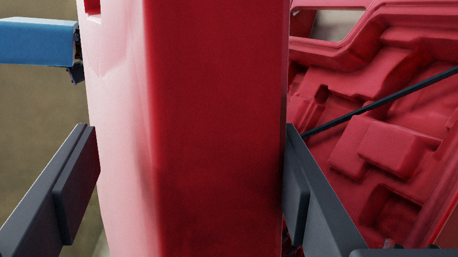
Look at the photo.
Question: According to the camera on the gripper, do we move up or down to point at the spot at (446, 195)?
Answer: down

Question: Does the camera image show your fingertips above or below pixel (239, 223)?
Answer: above

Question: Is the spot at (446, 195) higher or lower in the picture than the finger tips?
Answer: lower

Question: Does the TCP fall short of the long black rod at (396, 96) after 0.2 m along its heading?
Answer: no

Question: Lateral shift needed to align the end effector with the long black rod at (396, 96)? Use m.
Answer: right by 0.13 m

